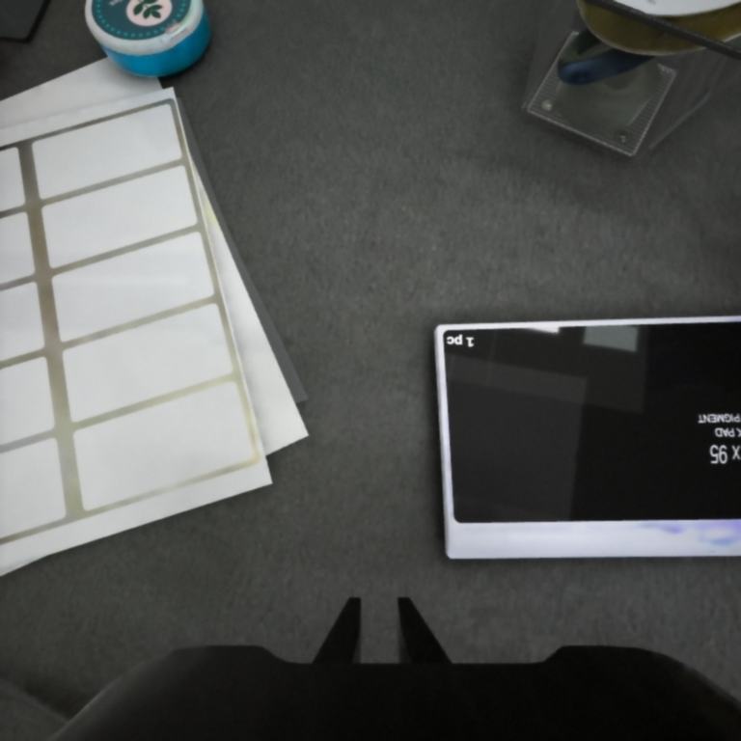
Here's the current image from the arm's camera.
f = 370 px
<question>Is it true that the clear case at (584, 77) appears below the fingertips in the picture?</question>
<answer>No.</answer>
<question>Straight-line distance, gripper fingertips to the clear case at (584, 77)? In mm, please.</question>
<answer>277 millimetres.</answer>
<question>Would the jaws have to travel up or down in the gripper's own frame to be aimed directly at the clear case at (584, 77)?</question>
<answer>Move up.</answer>
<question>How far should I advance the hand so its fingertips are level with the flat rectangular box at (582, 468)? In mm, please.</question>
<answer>The flat rectangular box at (582, 468): 69 millimetres.</answer>
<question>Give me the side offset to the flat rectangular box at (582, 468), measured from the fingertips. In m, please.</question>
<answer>Best guess: 0.10 metres right.</answer>
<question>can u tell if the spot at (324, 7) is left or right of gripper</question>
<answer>Going by the photo, left.</answer>
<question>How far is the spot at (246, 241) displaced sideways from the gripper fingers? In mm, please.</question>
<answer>For the spot at (246, 241): 82 millimetres left.</answer>
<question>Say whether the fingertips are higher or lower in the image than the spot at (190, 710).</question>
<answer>In the image, the fingertips appear higher than the spot at (190, 710).</answer>
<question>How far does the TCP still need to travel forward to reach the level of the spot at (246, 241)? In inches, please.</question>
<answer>Estimated 6 inches.</answer>
